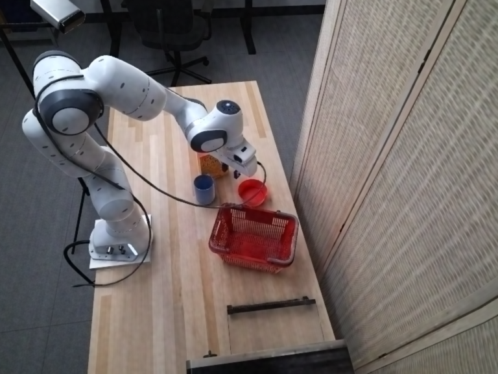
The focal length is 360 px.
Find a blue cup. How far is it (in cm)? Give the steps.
Location: (205, 191)
Endpoints: (202, 174), (205, 204)
Size in pixels = √((205 - 202)² + (204 - 174)²) = 30 px
Real size ≈ 11.9 cm
Depth = focal length · real size / size in pixels = 360 · 11.9 / 30 = 142.8 cm
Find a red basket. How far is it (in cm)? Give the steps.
Location: (255, 259)
Endpoints: (212, 228), (295, 246)
Size in pixels = √((295 - 212)² + (246 - 228)²) = 85 px
Real size ≈ 28.1 cm
Depth = focal length · real size / size in pixels = 360 · 28.1 / 85 = 119.0 cm
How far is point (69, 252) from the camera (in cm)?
213.2
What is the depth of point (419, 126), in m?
0.748
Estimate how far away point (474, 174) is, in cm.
60.0
